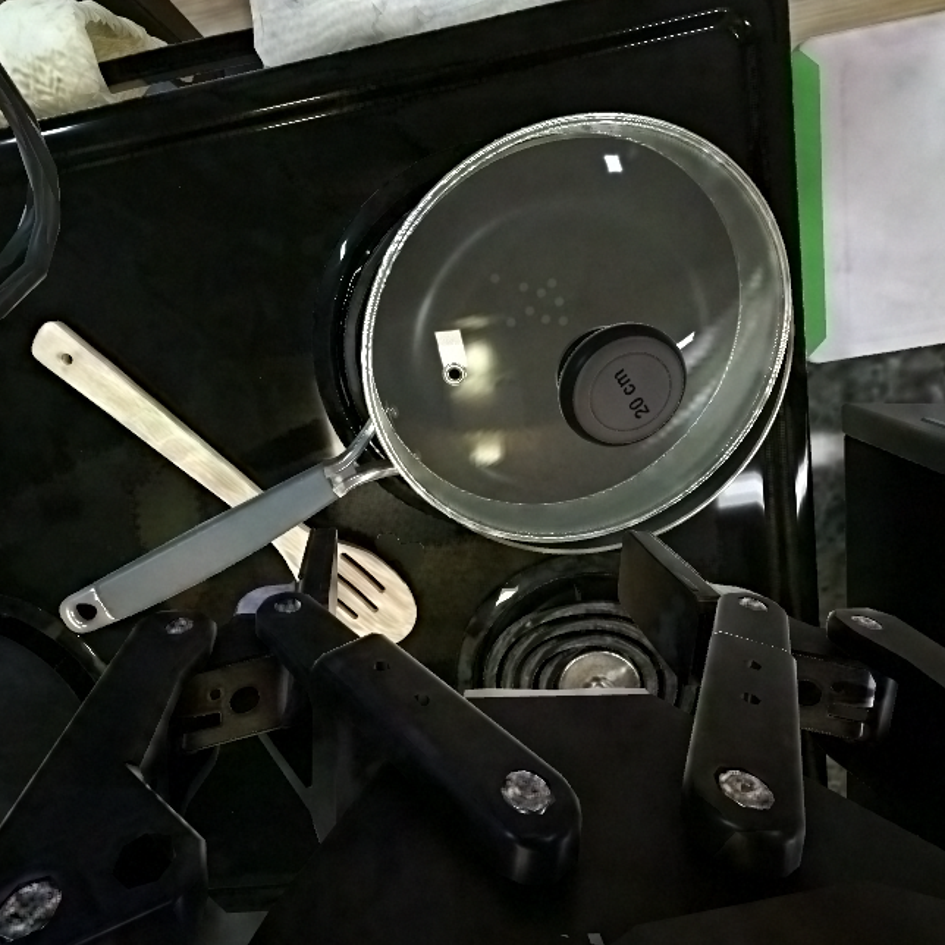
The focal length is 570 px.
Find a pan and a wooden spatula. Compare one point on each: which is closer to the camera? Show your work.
Pan: pixel (162, 567), depth ≈ 27.5 cm
Wooden spatula: pixel (184, 452), depth ≈ 35.9 cm
Depths: 27.5 < 35.9
Closer: pan
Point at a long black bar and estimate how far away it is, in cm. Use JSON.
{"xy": [148, 68], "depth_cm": 39.3}
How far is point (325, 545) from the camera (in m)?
0.140
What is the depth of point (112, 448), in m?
0.370
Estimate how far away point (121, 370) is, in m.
0.354
